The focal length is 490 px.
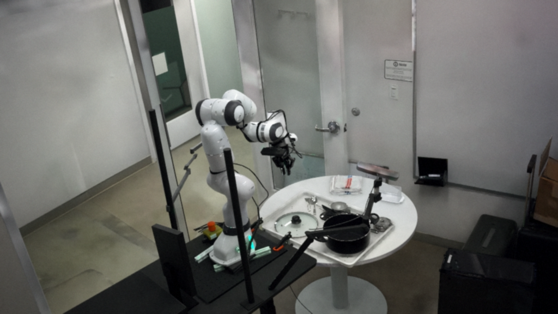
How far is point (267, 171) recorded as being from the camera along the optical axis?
397.3cm

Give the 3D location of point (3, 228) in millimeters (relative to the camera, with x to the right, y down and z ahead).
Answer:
(-1327, 343, 2378)

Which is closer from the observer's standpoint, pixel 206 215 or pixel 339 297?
pixel 339 297

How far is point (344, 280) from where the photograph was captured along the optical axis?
9.913 ft

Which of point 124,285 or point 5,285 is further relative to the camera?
point 5,285

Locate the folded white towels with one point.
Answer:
(343, 193)

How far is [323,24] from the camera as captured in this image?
3.058 meters

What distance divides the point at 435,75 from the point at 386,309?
1.498 metres

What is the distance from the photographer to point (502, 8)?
8.972 ft

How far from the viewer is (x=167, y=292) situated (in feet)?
6.560

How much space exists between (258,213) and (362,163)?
0.534 m

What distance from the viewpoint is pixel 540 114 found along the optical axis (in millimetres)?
2850

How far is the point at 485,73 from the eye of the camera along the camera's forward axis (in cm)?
292.8

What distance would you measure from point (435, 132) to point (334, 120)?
2.186 feet

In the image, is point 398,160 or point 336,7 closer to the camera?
point 336,7

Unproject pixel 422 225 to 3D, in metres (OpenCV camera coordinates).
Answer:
(1.055, 0.503, 3.626)

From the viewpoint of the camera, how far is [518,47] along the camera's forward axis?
277.1 centimetres

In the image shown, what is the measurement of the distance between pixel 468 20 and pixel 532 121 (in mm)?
702
